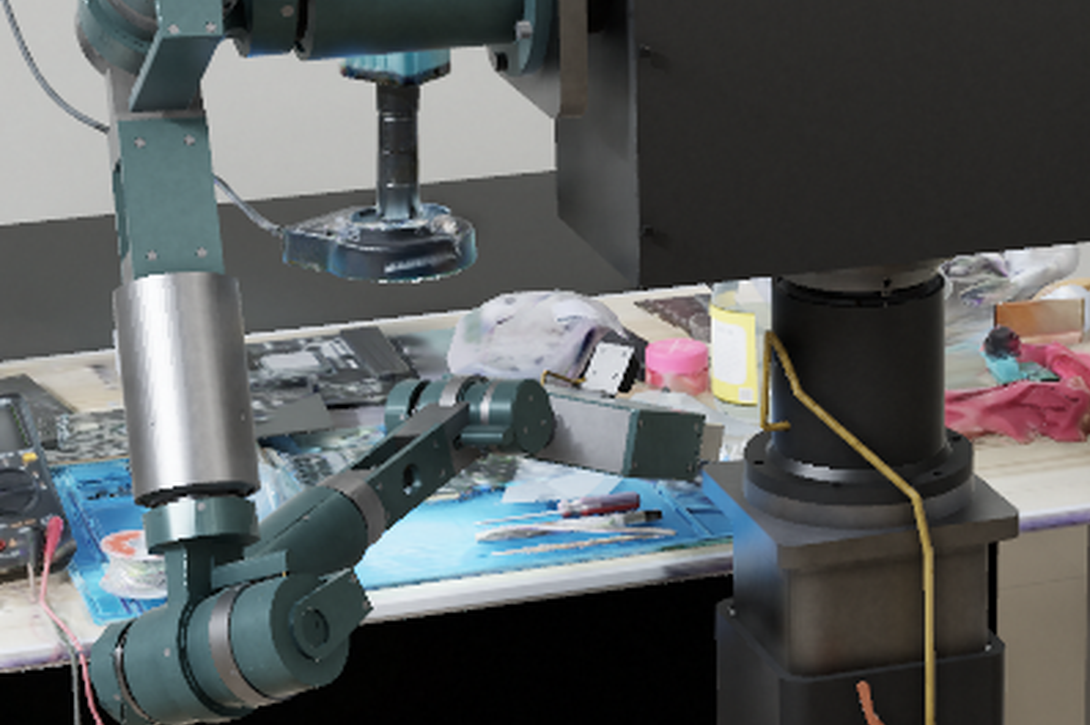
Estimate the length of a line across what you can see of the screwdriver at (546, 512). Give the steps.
Real span: about 11.4 cm
Opposite edges: (475, 523), (639, 499)
Apparent span = sqrt((639 - 475)^2 + (523 - 499)^2) = 166 px
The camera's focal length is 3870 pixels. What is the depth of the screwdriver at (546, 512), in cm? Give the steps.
Depth = focal length * real span / apparent span = 3870 * 11.4 / 166 = 265.8 cm
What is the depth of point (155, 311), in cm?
202.0
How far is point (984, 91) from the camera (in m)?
2.13
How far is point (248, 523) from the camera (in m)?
2.02
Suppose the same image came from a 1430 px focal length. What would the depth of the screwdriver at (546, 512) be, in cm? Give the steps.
Depth = focal length * real span / apparent span = 1430 * 11.4 / 166 = 98.2 cm
